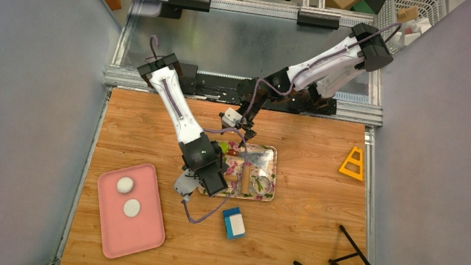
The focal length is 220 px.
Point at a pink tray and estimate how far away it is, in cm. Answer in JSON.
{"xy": [135, 233], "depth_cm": 80.3}
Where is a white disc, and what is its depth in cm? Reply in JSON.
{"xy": [134, 208], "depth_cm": 82.0}
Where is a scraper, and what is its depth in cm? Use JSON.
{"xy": [253, 157], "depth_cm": 88.0}
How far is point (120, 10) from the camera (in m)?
1.933
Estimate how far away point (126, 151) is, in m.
0.879
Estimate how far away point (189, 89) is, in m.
0.927
